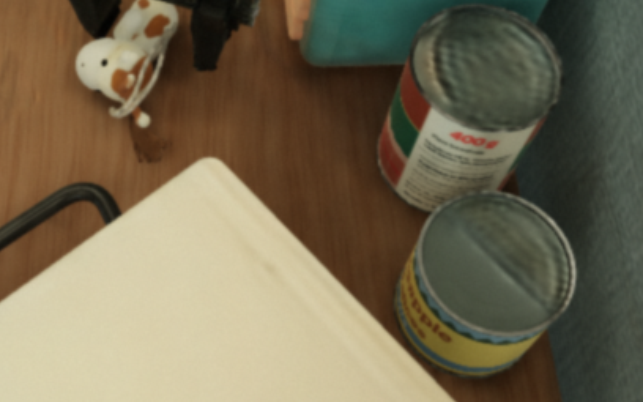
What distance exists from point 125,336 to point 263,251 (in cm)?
5.6

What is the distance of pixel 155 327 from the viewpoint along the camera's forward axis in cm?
33.9

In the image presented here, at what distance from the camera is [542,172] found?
0.52m

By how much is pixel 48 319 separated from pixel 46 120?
0.17 m

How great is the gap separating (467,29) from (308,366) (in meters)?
0.18

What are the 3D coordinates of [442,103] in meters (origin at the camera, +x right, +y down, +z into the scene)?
(0.049, -0.040, 0.424)

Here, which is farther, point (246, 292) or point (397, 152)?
point (397, 152)

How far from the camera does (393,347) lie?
0.35 m

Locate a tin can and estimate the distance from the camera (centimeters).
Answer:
(481, 327), 40.8 centimeters

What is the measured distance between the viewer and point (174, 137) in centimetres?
48.9

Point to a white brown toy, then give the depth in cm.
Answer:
(109,67), 47.2 cm

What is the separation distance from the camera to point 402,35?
0.47 metres

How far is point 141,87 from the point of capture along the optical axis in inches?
18.88

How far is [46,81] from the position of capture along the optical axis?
19.47 inches

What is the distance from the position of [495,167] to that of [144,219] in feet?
0.54

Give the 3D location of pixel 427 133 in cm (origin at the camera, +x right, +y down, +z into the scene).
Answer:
(4.4, -2.9, 43.5)

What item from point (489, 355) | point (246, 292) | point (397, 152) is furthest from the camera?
point (397, 152)

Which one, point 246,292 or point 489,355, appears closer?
point 246,292

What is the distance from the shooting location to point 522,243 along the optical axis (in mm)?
427
